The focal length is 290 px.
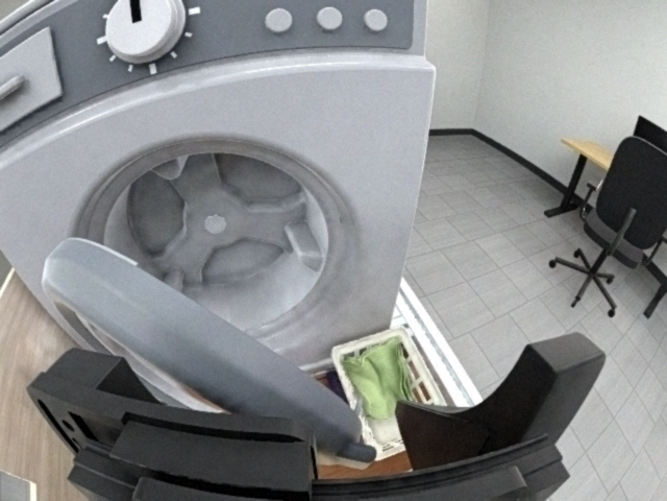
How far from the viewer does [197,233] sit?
30.2cm

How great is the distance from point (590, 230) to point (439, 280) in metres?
1.026

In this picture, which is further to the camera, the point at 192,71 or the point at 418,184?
the point at 418,184

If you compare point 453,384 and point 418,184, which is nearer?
point 418,184

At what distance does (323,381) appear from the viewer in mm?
374

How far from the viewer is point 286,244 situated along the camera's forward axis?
0.356 metres

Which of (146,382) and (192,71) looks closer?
(192,71)

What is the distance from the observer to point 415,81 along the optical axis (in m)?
0.166

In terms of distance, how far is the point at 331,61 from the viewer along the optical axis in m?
0.149

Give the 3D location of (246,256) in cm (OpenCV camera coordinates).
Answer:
(-11.3, 0.7, 36.4)

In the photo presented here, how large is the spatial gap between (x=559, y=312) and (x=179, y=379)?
197.4 centimetres

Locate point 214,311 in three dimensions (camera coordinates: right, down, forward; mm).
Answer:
(-150, 77, 337)

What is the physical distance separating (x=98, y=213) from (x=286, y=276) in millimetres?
232

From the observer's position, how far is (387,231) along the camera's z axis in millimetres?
247

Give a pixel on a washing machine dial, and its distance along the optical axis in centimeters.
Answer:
(126, 30), 9.0 centimeters

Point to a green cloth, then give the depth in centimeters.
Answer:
(379, 364), 34.9 centimeters

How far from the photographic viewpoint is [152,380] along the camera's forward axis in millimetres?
208

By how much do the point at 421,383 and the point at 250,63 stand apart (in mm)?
411

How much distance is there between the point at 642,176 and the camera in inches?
31.83
